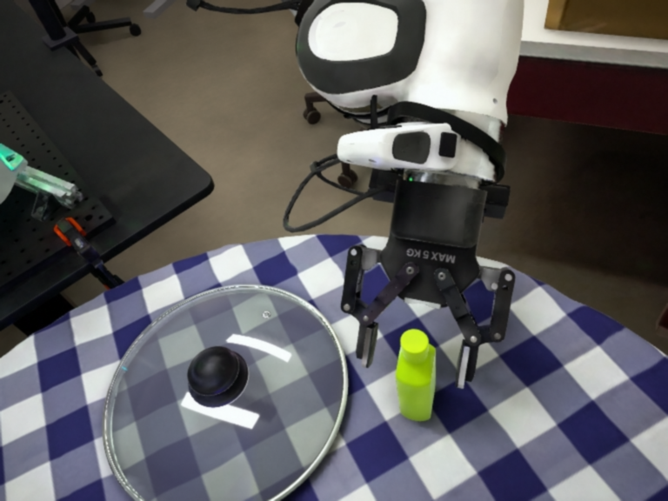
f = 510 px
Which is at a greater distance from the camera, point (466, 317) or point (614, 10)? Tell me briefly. Point (614, 10) is the farther one.
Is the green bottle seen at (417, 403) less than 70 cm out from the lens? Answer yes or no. yes
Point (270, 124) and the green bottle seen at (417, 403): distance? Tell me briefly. Around 172.0 cm, point to point.
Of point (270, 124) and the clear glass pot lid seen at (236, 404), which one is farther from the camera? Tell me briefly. Point (270, 124) lies farther out.
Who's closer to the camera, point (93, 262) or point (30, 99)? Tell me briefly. Point (93, 262).
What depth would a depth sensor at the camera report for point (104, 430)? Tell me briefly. I'd say 49.7 cm.
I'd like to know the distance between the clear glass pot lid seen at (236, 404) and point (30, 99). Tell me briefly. They're about 75.3 cm apart.
